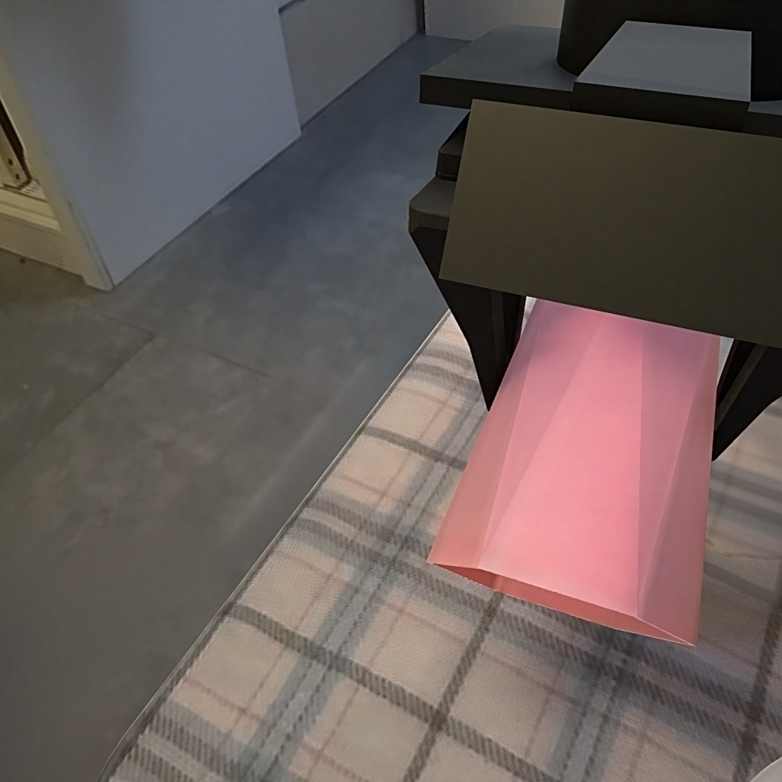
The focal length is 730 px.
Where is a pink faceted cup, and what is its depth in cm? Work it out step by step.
Location: (615, 445)
Edges: (476, 440), (708, 491)
Size in the image = √((708 - 476)² + (491 - 440)²) = 238 px
True size ≈ 6.2 cm
Distance = focal length × true size / size in the image = 730 × 6.2 / 238 = 19.0 cm
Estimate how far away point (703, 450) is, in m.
0.190
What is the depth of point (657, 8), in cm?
13.4
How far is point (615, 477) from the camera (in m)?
0.174
